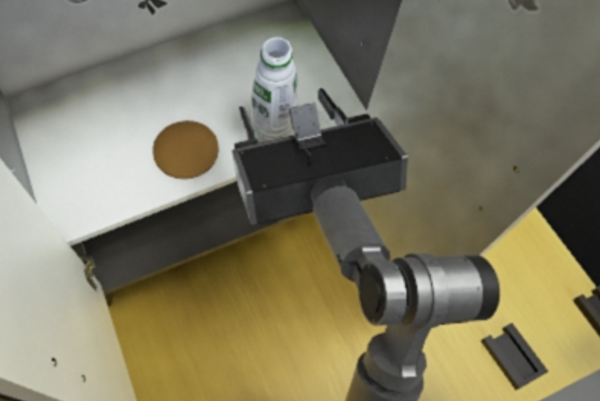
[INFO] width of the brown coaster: 9.5 cm
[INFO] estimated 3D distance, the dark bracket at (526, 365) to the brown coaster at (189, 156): 67.1 cm
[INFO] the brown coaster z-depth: 83.2 cm
